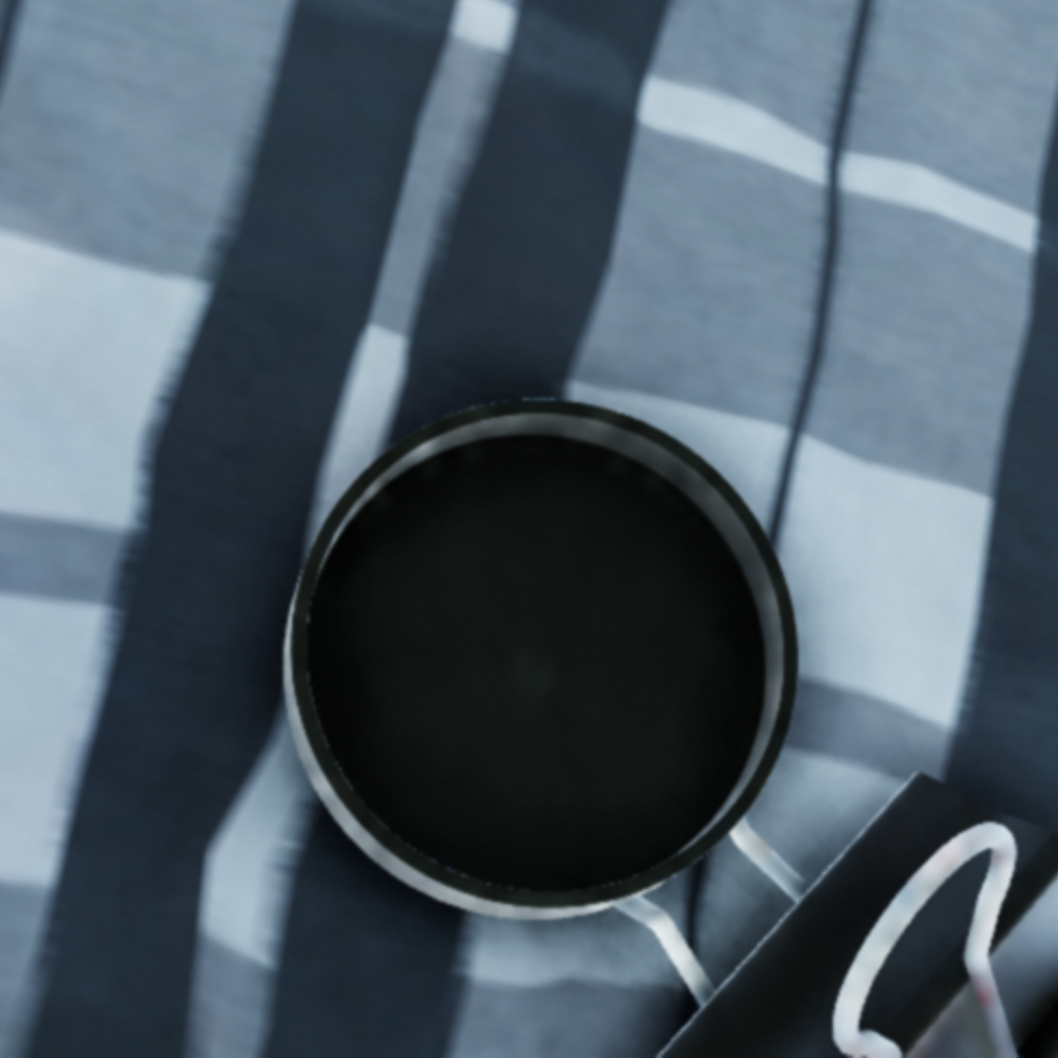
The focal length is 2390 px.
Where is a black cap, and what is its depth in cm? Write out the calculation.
Position in the image: (583, 606)
Endpoints: (322, 801), (752, 514)
Size in the image = √((752 − 322)² + (801 − 514)²) = 517 px
True size ≈ 3.3 cm
Depth = focal length × true size ÷ size in the image = 2390 × 3.3 ÷ 517 = 15.3 cm
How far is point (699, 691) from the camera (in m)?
0.158
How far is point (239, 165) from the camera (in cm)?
15.9
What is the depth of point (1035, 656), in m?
0.177
